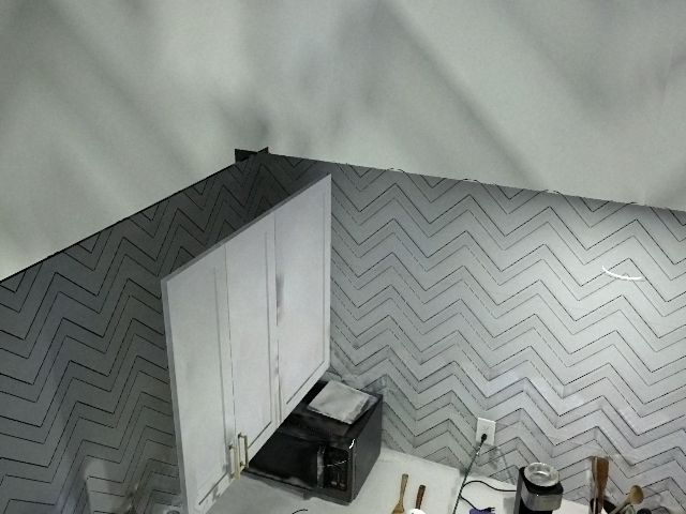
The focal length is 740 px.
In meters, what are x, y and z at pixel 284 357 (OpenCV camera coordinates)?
(-0.229, 0.392, 2.898)

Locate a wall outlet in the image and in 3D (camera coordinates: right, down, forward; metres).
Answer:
(490, 428), at (0.627, 0.732, 3.149)

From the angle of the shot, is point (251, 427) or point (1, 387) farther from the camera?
point (251, 427)

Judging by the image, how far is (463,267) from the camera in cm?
292.4

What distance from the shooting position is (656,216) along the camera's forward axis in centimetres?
255.7

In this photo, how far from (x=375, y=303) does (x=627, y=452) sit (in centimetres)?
116.6

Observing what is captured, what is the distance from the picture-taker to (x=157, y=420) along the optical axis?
2.742 meters

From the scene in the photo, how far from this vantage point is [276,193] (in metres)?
3.149

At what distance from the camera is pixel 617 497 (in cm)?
303.0

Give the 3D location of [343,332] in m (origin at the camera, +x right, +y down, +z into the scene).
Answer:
(0.002, 0.335, 3.279)

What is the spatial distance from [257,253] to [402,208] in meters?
0.674

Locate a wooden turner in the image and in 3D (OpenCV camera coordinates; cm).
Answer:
[605,471], at (103.9, 85.2, 293.4)

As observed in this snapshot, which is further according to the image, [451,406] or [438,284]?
[451,406]

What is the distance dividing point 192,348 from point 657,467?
1.893m

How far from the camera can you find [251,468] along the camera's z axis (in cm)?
320.6

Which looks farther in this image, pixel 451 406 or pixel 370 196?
pixel 451 406

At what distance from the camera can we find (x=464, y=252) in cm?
289.8

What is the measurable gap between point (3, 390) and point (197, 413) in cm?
59.7

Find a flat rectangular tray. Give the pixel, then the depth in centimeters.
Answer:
[354, 406], 312.4 centimeters

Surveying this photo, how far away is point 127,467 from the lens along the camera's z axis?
2.619 metres
